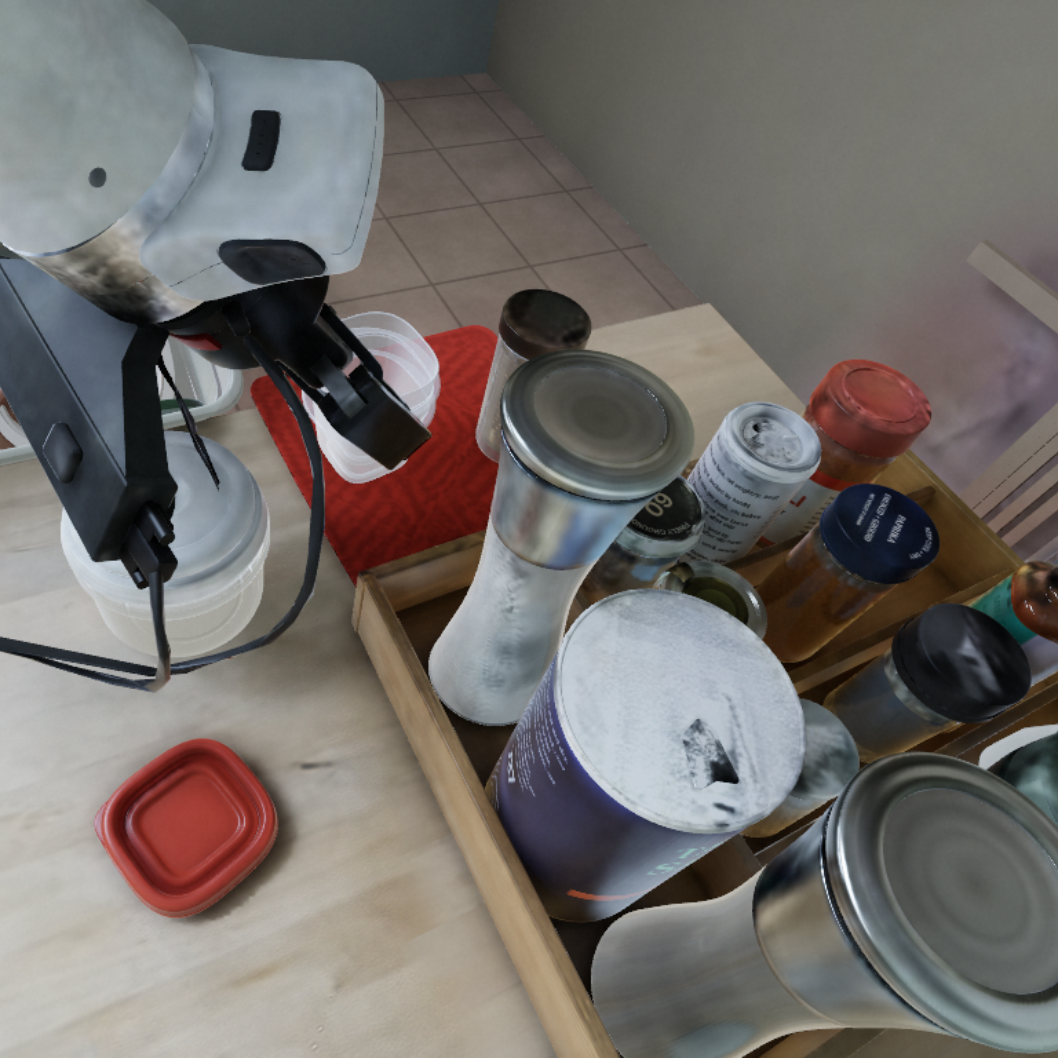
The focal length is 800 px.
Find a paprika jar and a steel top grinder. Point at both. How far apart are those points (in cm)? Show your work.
Paprika jar: pixel (827, 590), depth ≈ 38.8 cm
Steel top grinder: pixel (1033, 959), depth ≈ 17.8 cm
Difference across the image ≈ 8.8 cm
Depth difference = 38.8 - 17.8 = 21.0 cm
Total distance = √(difference across the image² + depth difference²) = √(8.8² + 21.0²) = 22.8 cm
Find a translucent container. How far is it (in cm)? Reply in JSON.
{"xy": [208, 623], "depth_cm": 38.2}
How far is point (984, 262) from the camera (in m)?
1.41
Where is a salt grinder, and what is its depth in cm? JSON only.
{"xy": [605, 437], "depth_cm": 25.8}
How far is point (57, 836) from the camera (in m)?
0.35
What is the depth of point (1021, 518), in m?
1.57
